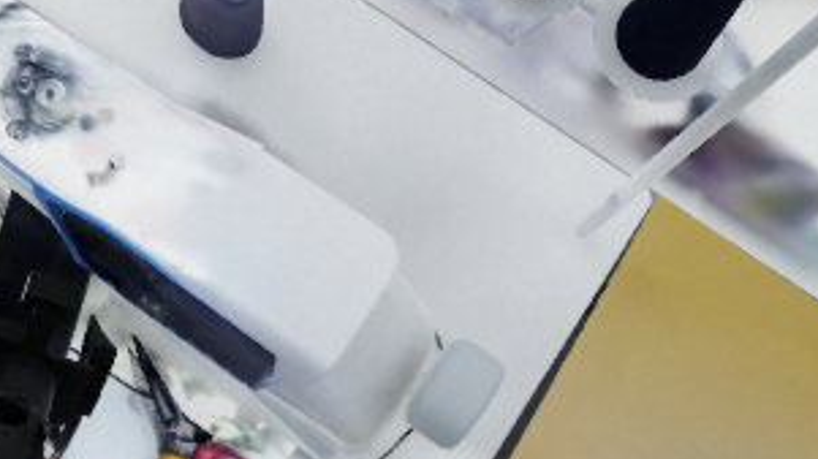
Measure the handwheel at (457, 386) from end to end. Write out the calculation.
Actual span ≈ 7.8 cm
Edge pixels: (425, 436), (483, 349)
Span in the image = √((483 − 425)² + (436 − 349)²) = 105 px
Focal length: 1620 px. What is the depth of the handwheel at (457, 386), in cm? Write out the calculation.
Distance from the camera = focal length × actual span / span in the image = 1620 × 7.8 / 105 = 120.3 cm
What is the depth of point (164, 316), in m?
1.211
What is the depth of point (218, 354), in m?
1.211
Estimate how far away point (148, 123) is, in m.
1.167
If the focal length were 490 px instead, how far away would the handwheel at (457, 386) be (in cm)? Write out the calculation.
Distance from the camera = focal length × actual span / span in the image = 490 × 7.8 / 105 = 36.4 cm
